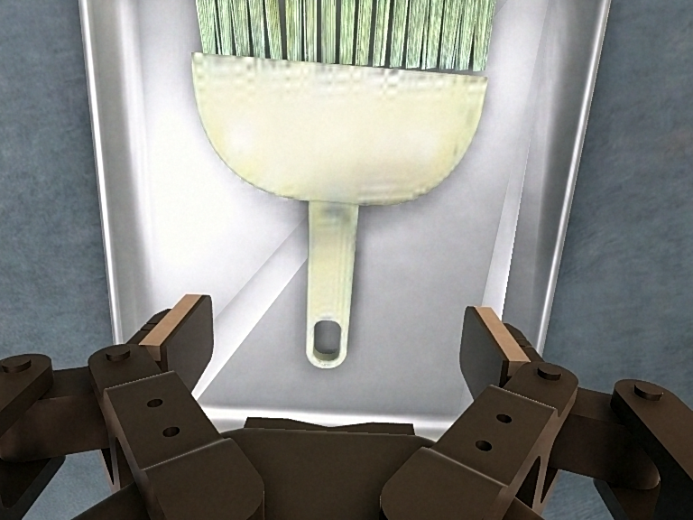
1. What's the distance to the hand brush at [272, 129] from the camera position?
approximately 0.201 m
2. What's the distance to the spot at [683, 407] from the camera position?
approximately 0.095 m
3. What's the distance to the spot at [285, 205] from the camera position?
approximately 0.220 m
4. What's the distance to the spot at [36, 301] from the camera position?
approximately 0.234 m
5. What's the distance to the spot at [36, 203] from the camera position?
approximately 0.220 m
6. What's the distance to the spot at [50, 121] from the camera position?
approximately 0.209 m
